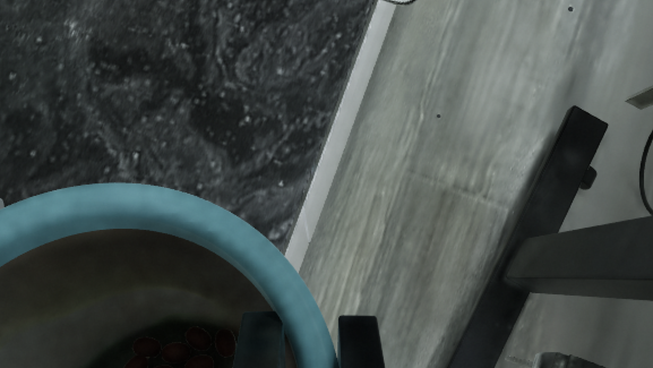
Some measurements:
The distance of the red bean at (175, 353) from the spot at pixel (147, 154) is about 11cm.
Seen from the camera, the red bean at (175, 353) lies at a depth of 16cm.
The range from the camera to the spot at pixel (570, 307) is 110cm.
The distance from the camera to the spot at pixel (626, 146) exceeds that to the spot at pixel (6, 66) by 89cm.
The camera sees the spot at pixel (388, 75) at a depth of 116cm.
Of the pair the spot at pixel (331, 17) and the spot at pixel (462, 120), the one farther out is the spot at pixel (462, 120).
